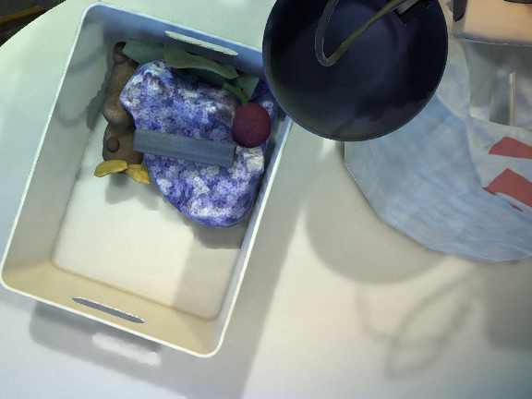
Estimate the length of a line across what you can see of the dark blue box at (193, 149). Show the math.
Physical size ≈ 13.2 cm
Edge pixels: (134, 139), (234, 156)
Size in the image = √((234 − 134)² + (156 − 139)²) = 101 px
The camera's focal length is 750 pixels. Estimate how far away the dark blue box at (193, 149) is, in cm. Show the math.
Depth = focal length × physical size / size in the image = 750 × 13.2 / 101 = 98.0 cm
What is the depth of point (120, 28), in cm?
102.8
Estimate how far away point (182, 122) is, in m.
0.99
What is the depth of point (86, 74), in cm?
101.0
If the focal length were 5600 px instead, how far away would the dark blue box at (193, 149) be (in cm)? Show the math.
Depth = focal length × physical size / size in the image = 5600 × 13.2 / 101 = 731.9 cm
